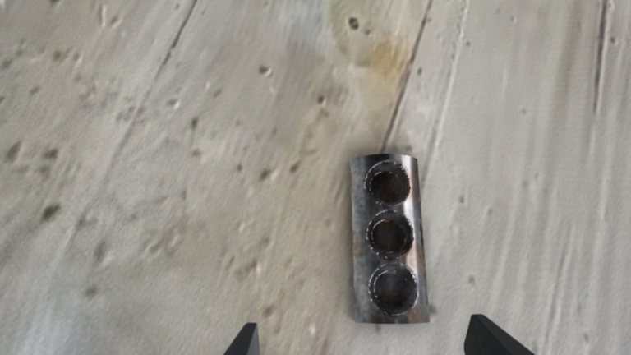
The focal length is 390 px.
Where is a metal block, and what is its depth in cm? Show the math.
Pixel: (381, 192)
Edge pixels: (385, 153), (392, 323)
Size in pixels = √((392 - 385)² + (323 - 153)²) = 170 px
Real size ≈ 7.4 cm
Distance = focal length × real size / size in pixels = 390 × 7.4 / 170 = 17.0 cm
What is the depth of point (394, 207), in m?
0.174
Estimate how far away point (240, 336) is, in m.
0.099
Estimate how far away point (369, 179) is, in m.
0.183
